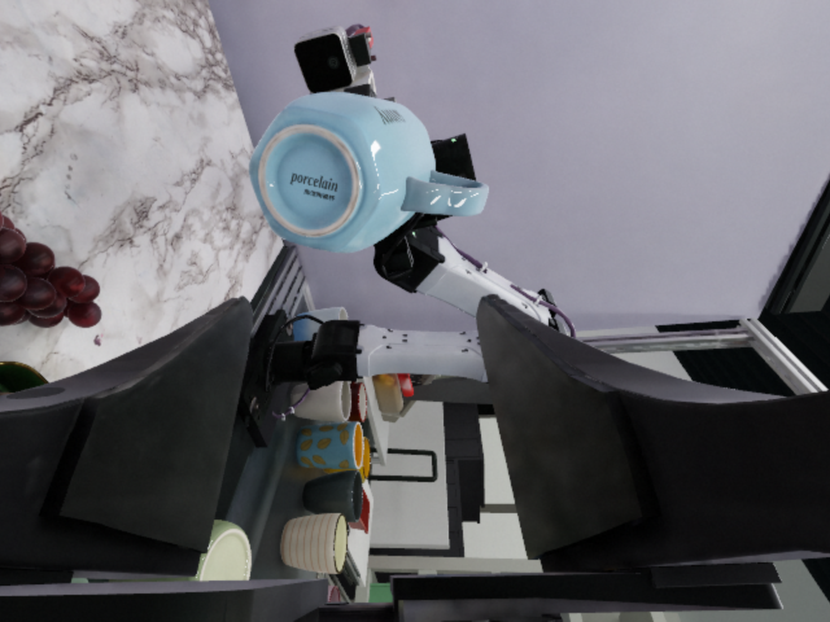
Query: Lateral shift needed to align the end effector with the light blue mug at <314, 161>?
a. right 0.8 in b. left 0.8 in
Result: b
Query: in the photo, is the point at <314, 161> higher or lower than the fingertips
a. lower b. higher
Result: b
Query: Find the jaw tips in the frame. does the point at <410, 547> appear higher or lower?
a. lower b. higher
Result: a
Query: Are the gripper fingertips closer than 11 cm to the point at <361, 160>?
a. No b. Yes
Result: b
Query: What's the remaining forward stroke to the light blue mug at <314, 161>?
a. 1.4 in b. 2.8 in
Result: b
